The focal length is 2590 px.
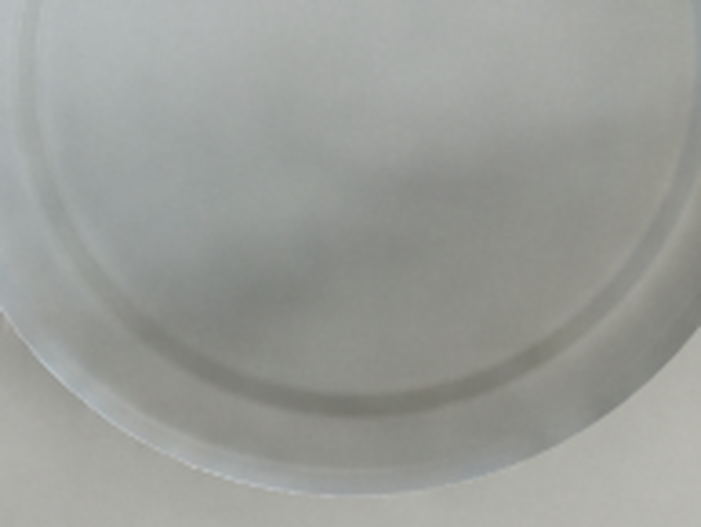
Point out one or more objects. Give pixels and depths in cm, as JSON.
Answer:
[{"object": "small white disc", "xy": [292, 81], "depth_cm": 12.3}]

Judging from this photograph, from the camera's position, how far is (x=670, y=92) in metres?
0.12

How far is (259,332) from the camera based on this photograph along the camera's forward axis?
0.12m

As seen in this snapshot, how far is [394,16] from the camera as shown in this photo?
0.12m

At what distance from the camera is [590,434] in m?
0.17

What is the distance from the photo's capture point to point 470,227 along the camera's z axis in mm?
124

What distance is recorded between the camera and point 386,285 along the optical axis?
123 mm

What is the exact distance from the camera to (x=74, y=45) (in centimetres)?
12.1

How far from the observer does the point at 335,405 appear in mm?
122
